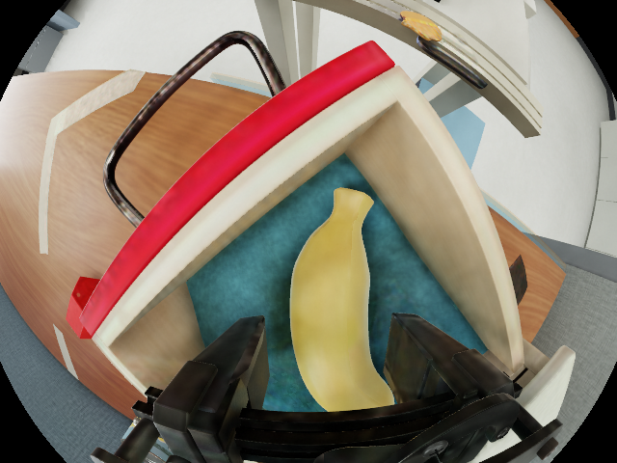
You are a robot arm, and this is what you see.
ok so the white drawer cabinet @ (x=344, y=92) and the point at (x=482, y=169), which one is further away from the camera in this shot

point at (x=482, y=169)

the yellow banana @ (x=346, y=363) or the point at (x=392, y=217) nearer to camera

yellow banana @ (x=346, y=363)

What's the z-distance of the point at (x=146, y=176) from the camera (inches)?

4.9

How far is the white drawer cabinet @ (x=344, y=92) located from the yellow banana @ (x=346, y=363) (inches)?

3.1

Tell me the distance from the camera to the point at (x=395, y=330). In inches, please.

2.8

